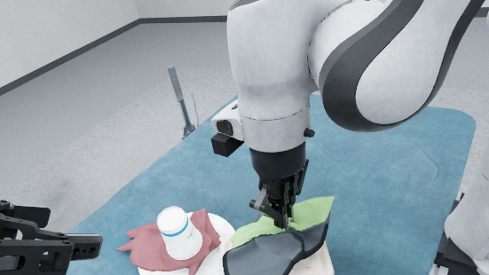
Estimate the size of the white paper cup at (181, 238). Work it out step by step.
Physical size ≈ 10.3 cm
Edges: (166, 208), (191, 257)
Apparent size = sqrt((191 - 166)^2 + (257 - 208)^2) = 55 px
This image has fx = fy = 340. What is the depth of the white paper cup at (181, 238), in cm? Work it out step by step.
Depth = focal length * physical size / apparent size = 340 * 10.3 / 55 = 63.7 cm
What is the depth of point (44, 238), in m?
0.26
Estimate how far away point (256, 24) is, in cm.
33.3
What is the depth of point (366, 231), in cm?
63.9
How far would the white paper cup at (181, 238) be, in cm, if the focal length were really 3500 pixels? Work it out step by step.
Depth = focal length * physical size / apparent size = 3500 * 10.3 / 55 = 655.5 cm
